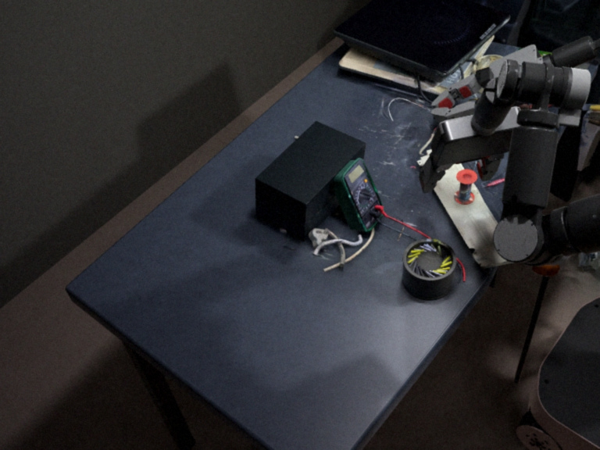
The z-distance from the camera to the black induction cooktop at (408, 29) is 1.84 meters.
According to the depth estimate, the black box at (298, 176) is 1.52 meters from the camera.
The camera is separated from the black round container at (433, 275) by 1.41 meters.
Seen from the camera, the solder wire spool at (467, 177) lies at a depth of 1.54 meters.
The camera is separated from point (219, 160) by 1.76 meters.
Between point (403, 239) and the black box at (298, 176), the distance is 0.27 meters.
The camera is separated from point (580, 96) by 1.03 meters.
